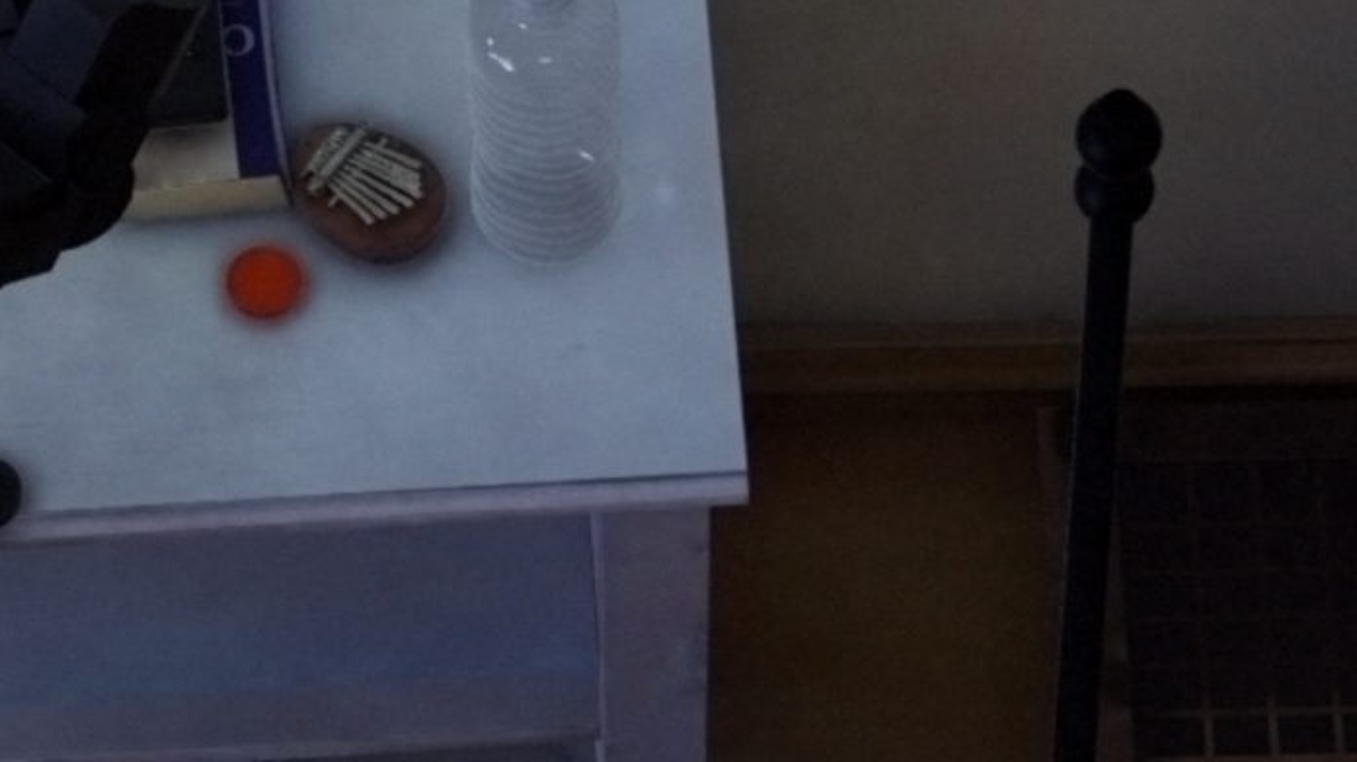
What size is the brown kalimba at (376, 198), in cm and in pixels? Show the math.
Physical span ≈ 7.2 cm
Edge pixels: (291, 152), (440, 233)
Apparent span = √((440 - 291)² + (233 - 152)²) = 170 px
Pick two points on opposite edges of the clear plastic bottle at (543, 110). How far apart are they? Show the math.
Physical span ≈ 6.2 cm
Edge pixels: (470, 111), (621, 109)
Apparent span = √((621 - 470)² + (111 - 109)²) = 151 px
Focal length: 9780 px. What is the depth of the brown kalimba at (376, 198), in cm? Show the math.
Distance from the camera = focal length × physical span / apparent span = 9780 × 7.2 / 170 = 414.2 cm
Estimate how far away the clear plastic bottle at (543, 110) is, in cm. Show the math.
Distance from the camera = focal length × physical span / apparent span = 9780 × 6.2 / 151 = 401.6 cm
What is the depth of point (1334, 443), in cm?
474.3
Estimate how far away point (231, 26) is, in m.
4.146
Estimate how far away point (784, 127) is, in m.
4.605
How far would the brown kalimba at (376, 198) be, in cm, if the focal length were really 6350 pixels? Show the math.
Distance from the camera = focal length × physical span / apparent span = 6350 × 7.2 / 170 = 268.9 cm
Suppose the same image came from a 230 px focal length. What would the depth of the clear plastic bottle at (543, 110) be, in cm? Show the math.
Distance from the camera = focal length × physical span / apparent span = 230 × 6.2 / 151 = 9.4 cm
